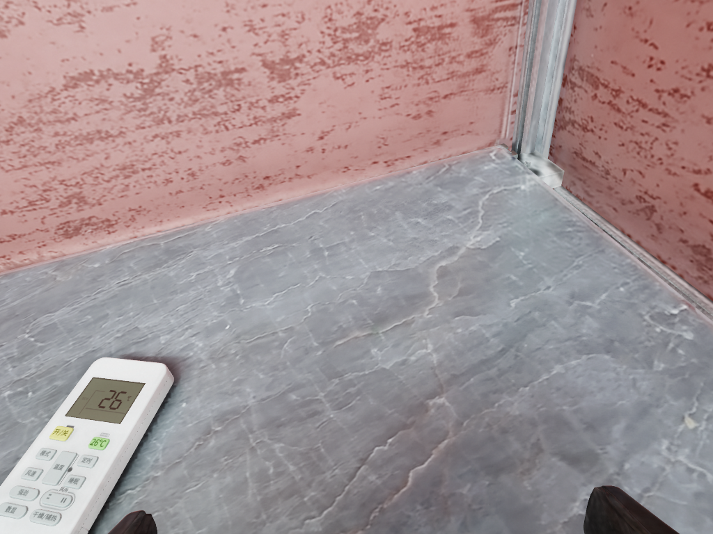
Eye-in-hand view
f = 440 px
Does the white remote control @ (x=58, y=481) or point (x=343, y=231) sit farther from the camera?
point (x=343, y=231)

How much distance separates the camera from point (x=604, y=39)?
37.4 cm

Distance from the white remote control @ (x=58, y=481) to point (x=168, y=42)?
30.9 cm

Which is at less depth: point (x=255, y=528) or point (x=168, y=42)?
point (x=255, y=528)

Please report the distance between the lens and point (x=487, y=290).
31.2 cm

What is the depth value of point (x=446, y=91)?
43.9 cm

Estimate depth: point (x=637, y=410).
23.5 cm

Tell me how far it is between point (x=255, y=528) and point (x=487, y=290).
20.5 cm

